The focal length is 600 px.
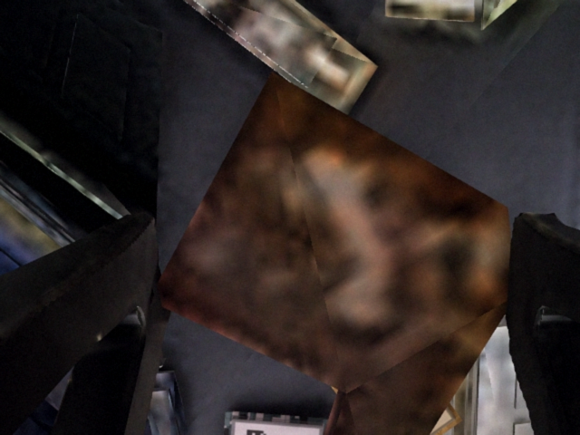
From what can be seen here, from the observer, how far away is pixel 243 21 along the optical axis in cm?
11.5

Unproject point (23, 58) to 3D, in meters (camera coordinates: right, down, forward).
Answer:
(-0.043, -0.026, 0.096)

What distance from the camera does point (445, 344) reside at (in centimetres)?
8.6

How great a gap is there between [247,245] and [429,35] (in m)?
0.065

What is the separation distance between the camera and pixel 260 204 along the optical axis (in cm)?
8.3

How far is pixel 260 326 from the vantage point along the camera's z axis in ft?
0.278

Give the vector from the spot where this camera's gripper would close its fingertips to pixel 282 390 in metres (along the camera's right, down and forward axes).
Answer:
(-0.008, 0.033, 0.046)

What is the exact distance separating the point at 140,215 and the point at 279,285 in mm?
21

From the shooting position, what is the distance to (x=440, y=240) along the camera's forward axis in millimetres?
85

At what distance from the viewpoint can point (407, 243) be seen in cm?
8.4

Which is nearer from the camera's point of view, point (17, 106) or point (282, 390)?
point (17, 106)

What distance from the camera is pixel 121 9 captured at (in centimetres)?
11.3

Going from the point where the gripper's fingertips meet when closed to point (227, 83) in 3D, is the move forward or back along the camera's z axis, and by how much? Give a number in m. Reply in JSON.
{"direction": "forward", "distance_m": 0.034}

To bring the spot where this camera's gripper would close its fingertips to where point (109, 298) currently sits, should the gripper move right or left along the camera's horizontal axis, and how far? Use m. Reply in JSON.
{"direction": "left", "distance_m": 0.025}

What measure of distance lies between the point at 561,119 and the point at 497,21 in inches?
0.98

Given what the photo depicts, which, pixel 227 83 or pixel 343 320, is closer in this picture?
pixel 343 320

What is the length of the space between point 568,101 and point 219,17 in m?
0.075

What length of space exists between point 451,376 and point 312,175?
1.39 inches

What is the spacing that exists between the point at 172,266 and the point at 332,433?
0.033 meters

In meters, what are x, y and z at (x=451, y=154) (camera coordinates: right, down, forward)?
(0.034, -0.013, 0.126)

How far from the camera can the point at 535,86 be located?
0.409 feet

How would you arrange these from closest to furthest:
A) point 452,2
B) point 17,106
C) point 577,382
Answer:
point 577,382 → point 17,106 → point 452,2

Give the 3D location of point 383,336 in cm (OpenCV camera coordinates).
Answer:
(1.3, 1.7, 8.5)

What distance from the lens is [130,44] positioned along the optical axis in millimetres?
110

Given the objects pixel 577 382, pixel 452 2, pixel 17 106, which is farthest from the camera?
pixel 452 2

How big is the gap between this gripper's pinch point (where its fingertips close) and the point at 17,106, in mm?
54

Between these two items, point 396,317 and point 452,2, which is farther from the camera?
point 452,2
